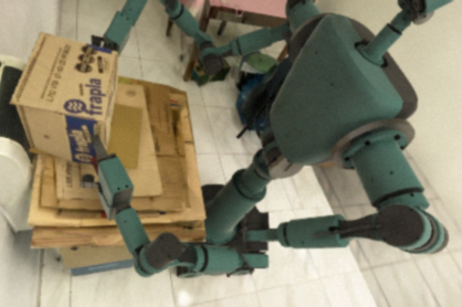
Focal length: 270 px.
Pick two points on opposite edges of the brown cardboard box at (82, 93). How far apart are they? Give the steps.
Actual span ≈ 28.9 cm
Edge pixels: (67, 160), (93, 45)
Span in the image = √((93 - 67)² + (160 - 45)²) = 118 px
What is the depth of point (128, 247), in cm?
53.0
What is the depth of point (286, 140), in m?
0.758
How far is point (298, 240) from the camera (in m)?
0.575
